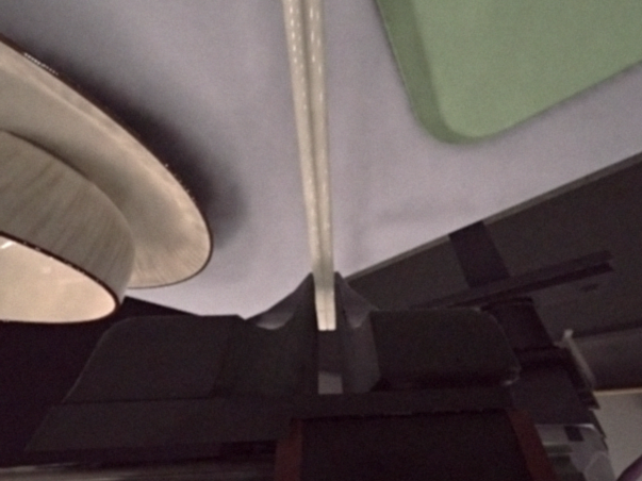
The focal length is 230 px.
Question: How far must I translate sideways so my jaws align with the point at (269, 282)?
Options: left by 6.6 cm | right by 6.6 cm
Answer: left by 6.6 cm

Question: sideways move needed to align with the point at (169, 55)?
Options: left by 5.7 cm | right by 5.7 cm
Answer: left by 5.7 cm

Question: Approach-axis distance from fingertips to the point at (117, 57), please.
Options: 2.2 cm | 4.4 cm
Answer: 4.4 cm

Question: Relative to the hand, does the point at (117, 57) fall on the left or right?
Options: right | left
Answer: left

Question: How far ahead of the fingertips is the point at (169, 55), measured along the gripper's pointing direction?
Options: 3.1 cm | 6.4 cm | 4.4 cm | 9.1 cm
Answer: 4.4 cm

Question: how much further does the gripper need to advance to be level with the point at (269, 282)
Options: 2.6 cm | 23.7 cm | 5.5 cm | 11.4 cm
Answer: 5.5 cm

